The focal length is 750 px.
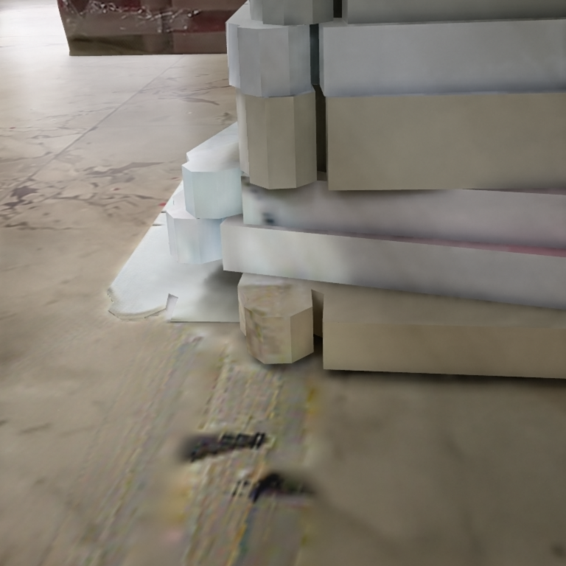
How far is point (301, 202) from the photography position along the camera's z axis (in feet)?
1.423

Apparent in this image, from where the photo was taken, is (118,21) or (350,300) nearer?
(350,300)

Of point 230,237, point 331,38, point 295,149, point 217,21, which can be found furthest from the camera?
point 217,21

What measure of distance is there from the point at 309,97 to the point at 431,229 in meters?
0.099

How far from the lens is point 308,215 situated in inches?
17.16

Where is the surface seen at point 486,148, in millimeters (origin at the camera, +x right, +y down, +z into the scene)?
(106, -71, 392)

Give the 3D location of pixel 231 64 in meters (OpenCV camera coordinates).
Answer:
(-0.029, -0.123, 0.422)

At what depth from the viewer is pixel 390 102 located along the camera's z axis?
38.5cm

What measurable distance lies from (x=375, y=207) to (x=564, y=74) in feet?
0.390

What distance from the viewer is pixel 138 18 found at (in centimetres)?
151.5

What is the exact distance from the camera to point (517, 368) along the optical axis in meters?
0.394

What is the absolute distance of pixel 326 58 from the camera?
1.255 ft

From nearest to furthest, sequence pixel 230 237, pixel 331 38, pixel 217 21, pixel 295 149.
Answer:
pixel 331 38 → pixel 295 149 → pixel 230 237 → pixel 217 21

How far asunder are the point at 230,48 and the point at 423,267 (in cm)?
16.3

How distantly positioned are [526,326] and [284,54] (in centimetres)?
18.8

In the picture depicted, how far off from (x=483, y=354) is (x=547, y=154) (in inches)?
4.32

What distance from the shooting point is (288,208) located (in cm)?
43.8

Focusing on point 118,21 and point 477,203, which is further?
point 118,21

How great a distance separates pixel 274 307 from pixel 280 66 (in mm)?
129

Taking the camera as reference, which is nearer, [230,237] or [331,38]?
[331,38]

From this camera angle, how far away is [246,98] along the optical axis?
0.404 meters

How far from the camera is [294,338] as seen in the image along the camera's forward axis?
1.351ft

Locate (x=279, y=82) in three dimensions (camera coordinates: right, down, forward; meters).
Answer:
(-0.002, -0.106, 0.393)
